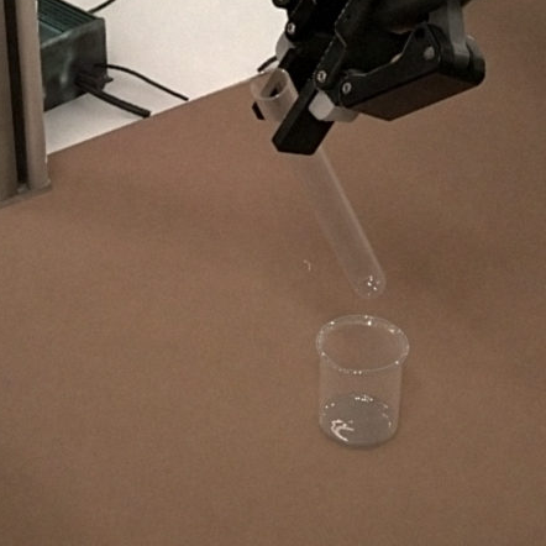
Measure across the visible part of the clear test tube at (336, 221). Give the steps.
Real span ~ 1.7 cm
Endpoints: (322, 229), (354, 213)
Span in the image = sqrt((354 - 322)**2 + (229 - 213)**2) = 36 px
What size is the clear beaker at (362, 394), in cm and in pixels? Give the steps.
Real span ~ 7.2 cm
Endpoints: (362, 315), (362, 448)
Span in the image = 448 - 315 = 133 px
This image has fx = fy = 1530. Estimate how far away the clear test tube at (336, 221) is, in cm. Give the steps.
Distance = focal length * real span / span in the image = 1530 * 1.7 / 36 = 72.2 cm
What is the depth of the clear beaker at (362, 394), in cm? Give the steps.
Distance = focal length * real span / span in the image = 1530 * 7.2 / 133 = 82.8 cm
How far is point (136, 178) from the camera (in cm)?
108.4
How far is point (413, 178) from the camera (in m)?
1.075
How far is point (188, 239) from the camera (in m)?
1.019
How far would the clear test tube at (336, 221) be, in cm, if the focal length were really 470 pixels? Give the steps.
Distance = focal length * real span / span in the image = 470 * 1.7 / 36 = 22.2 cm
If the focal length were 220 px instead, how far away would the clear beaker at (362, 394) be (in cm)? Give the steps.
Distance = focal length * real span / span in the image = 220 * 7.2 / 133 = 11.9 cm
